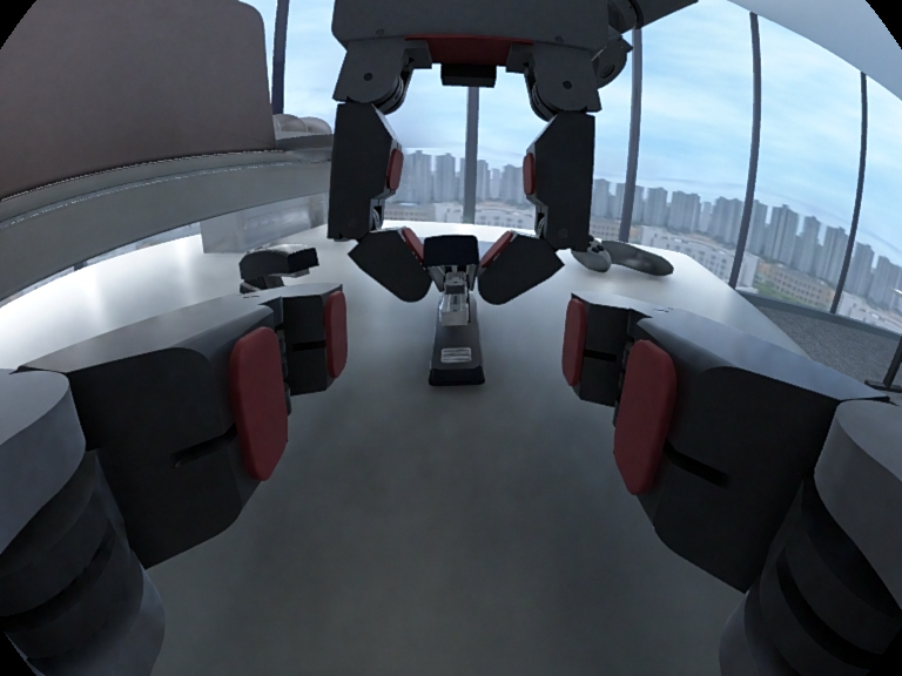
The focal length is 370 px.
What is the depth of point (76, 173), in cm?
14.5
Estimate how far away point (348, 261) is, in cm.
43.7
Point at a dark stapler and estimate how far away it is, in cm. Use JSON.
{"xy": [450, 262], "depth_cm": 18.1}
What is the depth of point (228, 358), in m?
0.064
